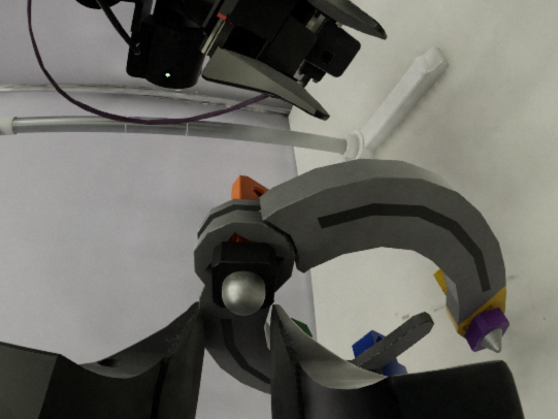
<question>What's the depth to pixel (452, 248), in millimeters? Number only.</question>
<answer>121</answer>
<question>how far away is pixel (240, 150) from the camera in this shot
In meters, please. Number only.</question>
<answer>0.737</answer>
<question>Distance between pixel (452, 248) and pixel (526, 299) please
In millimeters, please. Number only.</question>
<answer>158</answer>
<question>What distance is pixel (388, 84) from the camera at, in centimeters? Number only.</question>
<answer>41.4</answer>
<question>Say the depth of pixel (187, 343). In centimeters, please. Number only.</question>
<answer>9.2</answer>
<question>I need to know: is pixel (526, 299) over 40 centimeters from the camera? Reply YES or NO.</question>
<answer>NO.</answer>
